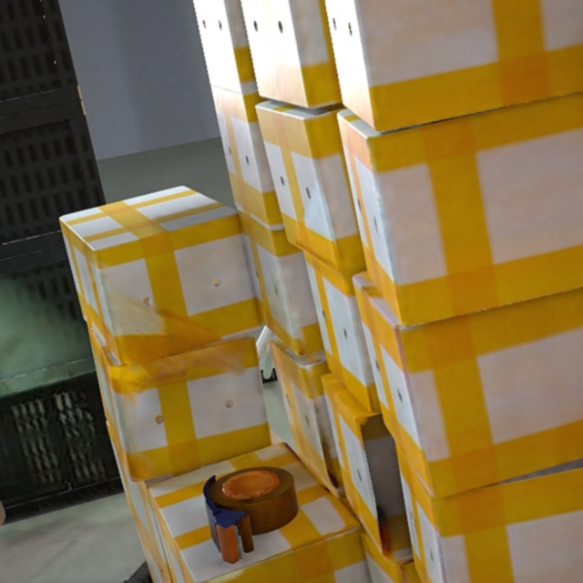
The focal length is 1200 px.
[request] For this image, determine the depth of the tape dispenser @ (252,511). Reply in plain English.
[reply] Close to 1.52 meters.
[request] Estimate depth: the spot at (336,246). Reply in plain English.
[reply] The camera is 1.32 meters from the spot at (336,246).
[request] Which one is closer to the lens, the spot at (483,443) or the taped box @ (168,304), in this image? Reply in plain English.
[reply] That's the spot at (483,443).
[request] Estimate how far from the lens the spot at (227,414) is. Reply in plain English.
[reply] It's 1.77 meters away.
